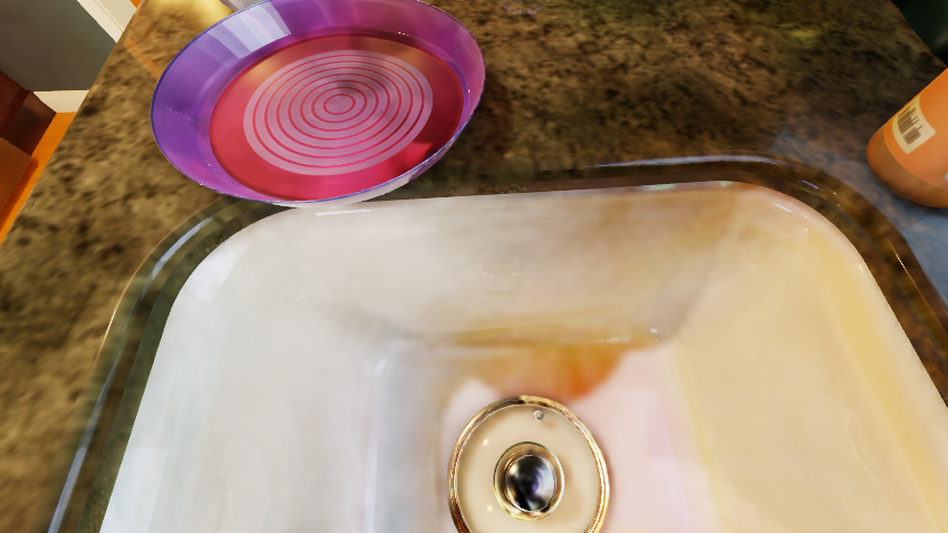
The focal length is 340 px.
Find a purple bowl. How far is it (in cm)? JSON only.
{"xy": [251, 69], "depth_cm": 23.0}
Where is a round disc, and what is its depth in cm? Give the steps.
Location: (533, 471)
Edges: (446, 487), (609, 487)
Apparent span = 609 − 446 = 163 px
True span ≈ 15.5 cm
Distance from the camera = focal length × true span ÷ apparent span = 340 × 15.5 ÷ 163 = 32.3 cm
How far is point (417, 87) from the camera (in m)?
0.224
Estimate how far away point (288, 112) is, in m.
0.213
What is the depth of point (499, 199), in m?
0.226
